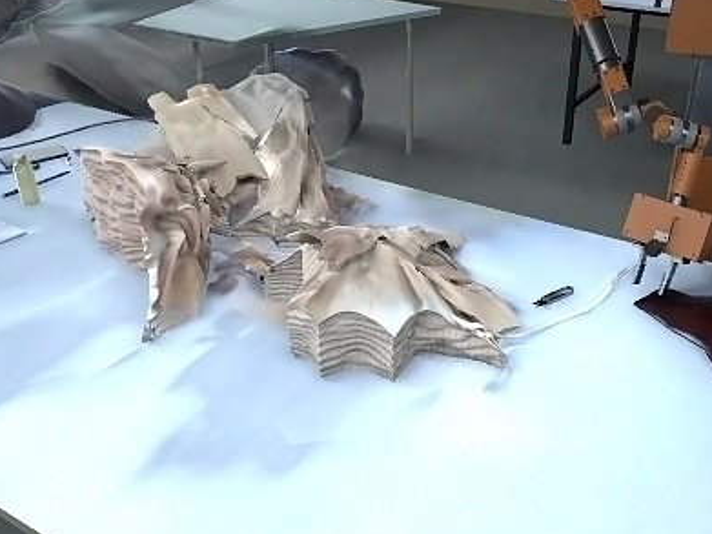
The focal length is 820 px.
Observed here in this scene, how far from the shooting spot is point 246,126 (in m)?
1.939

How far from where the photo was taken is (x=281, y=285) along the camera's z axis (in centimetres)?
162.3

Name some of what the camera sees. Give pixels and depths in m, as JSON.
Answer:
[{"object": "piled beige cloth", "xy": [390, 267], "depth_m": 1.456}]

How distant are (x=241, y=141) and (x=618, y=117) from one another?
85.3 centimetres

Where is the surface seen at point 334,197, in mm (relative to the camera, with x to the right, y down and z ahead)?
(-52, -166, 1959)

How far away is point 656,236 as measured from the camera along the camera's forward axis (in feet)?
5.003

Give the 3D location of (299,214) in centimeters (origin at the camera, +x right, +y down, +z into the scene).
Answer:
(-12.3, -11.5, 178.6)

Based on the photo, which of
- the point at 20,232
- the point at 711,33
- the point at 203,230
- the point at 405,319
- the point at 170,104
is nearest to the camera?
the point at 405,319

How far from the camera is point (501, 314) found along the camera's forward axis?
1.503 m

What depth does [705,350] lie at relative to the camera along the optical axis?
4.655 feet

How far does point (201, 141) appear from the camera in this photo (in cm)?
191.9

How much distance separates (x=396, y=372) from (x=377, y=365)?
0.112ft

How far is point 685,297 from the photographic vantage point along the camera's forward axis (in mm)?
1554

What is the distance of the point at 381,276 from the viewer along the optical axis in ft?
4.699

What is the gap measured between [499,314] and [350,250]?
302mm

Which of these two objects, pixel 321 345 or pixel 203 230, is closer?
pixel 321 345

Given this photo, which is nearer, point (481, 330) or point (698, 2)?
point (481, 330)

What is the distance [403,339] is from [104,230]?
0.791m
